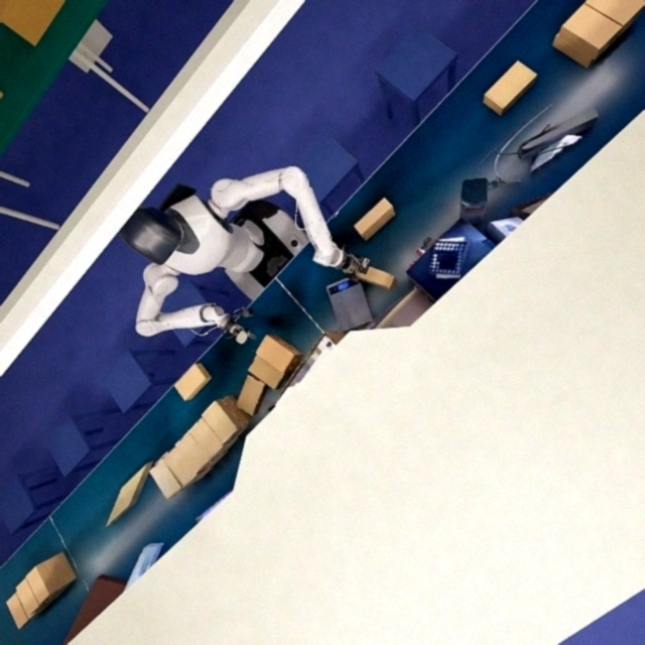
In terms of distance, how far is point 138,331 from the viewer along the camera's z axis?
1722mm

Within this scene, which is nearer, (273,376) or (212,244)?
(212,244)

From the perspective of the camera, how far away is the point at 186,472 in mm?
1882

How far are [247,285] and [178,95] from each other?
189.9 centimetres

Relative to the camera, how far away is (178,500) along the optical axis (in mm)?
2083

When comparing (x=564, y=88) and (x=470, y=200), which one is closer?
(x=470, y=200)

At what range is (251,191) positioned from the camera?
58.08 inches

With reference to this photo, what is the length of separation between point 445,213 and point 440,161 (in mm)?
254

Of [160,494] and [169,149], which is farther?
[160,494]

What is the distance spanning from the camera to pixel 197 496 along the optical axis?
6.717ft

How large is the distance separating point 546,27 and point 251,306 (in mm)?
1907

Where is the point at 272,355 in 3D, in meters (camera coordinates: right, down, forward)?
(-0.251, 0.165, 1.822)

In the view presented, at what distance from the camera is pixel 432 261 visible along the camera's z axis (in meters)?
1.557

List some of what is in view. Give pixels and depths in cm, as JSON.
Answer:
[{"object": "brown cardboard box", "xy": [274, 350], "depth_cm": 182.0}, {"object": "stacked brown box", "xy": [211, 444], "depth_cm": 184.7}, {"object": "grey digital scale", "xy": [349, 297], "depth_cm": 181.7}]

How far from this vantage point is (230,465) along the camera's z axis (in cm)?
199.4

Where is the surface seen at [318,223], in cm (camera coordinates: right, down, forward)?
(-1.4, -40.3, 147.0)

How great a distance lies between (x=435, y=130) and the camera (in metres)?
1.753

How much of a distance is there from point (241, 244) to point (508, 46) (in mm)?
1545
